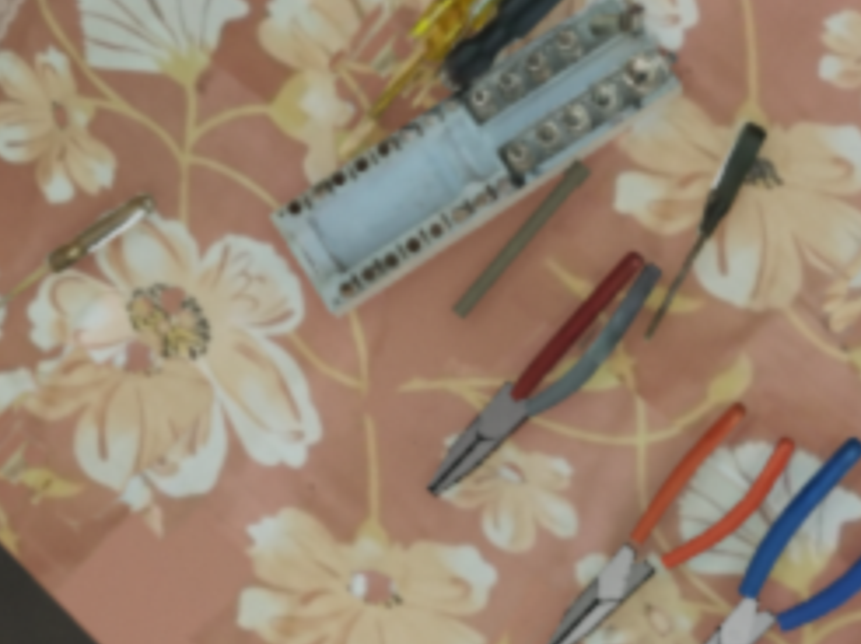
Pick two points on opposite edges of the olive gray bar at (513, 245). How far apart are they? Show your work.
Physical size ≈ 9.7 cm
Edges: (455, 313), (583, 165)
Size in pixels = √((583 - 455)² + (313 - 165)²) = 196 px
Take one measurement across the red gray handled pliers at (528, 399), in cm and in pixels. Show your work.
Physical size ≈ 15.4 cm
Edges: (441, 493), (654, 266)
Size in pixels = √((654 - 441)² + (493 - 266)²) = 311 px
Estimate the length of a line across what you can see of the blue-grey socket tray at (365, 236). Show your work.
Physical size ≈ 20.7 cm
Edges: (301, 267), (650, 38)
Size in pixels = √((650 - 301)² + (267 - 38)²) = 417 px
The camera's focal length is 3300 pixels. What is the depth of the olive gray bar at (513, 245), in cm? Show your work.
Distance = focal length · physical size / size in pixels = 3300 · 9.7 / 196 = 163.3 cm
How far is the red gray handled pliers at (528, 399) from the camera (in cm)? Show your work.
Distance = focal length · physical size / size in pixels = 3300 · 15.4 / 311 = 163.4 cm
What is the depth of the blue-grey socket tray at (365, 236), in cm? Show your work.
Distance = focal length · physical size / size in pixels = 3300 · 20.7 / 417 = 163.8 cm
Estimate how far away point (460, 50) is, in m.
1.638
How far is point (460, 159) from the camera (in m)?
1.638
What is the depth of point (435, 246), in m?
1.635
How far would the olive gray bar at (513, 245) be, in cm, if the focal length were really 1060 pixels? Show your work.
Distance = focal length · physical size / size in pixels = 1060 · 9.7 / 196 = 52.5 cm
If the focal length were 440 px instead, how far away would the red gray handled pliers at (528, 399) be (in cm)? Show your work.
Distance = focal length · physical size / size in pixels = 440 · 15.4 / 311 = 21.8 cm
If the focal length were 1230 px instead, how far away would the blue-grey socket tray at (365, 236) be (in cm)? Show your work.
Distance = focal length · physical size / size in pixels = 1230 · 20.7 / 417 = 61.1 cm
